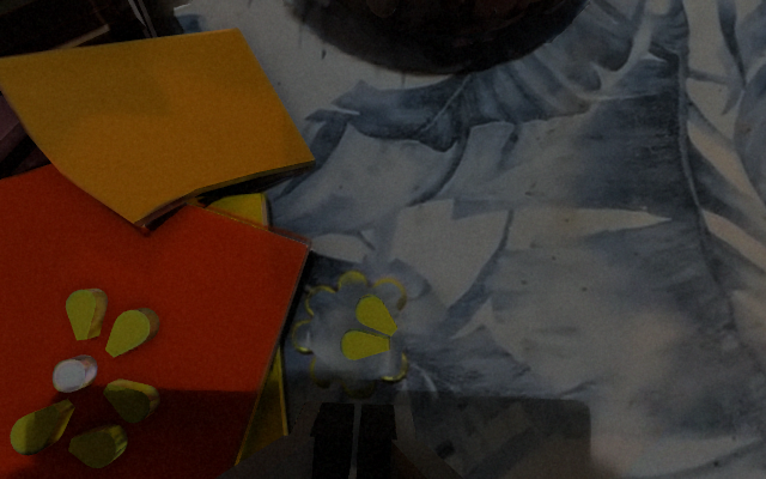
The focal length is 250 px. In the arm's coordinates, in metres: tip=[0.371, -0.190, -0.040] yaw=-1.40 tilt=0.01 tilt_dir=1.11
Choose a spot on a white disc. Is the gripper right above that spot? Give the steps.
White disc: at (68, 377)
Going straight down, the gripper lands at: (364, 377)
Offset right in the picture ≈ -0.106 m
Offset up in the picture ≈ 0.004 m
Picture right, in the arm's axes = (cos(yaw), sin(yaw)) = (cos(-1.40), sin(-1.40)) = (0.170, -0.985)
Picture up, in the arm's axes = (-sin(yaw), cos(yaw)) = (0.985, 0.170)
Move = offset right × picture right + offset up × picture up = -0.106 × (0.170, -0.985) + 0.004 × (0.985, 0.170) = (-0.014, 0.105) m
Target = tip + move = (0.371, -0.190) + (-0.014, 0.105) = (0.357, -0.085) m
Length of the move = √((-0.014)² + 0.105²) = 0.106 m
Lined up (within 0.02 m)? 0.106 ≥ 0.02, so no
